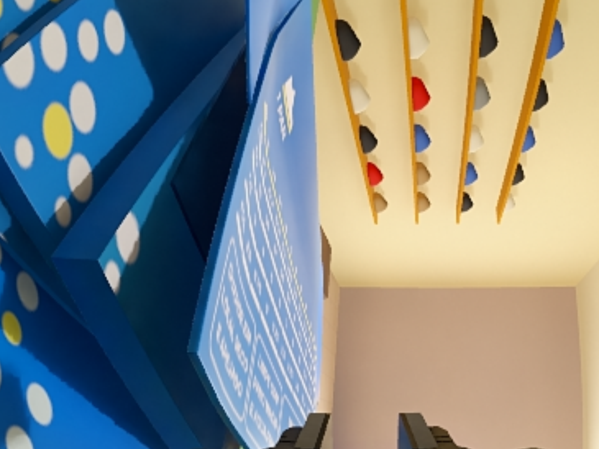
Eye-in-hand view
<question>the depth at the spot at pixel 118,90?</question>
<answer>around 8.4 inches</answer>
<question>the camera and the flat blue box at 265,276 more than 6 inches apart? Yes or no?</question>
<answer>yes</answer>
<question>what is distance of the spot at pixel 240,40 to the camera</question>
<answer>around 12.9 inches</answer>
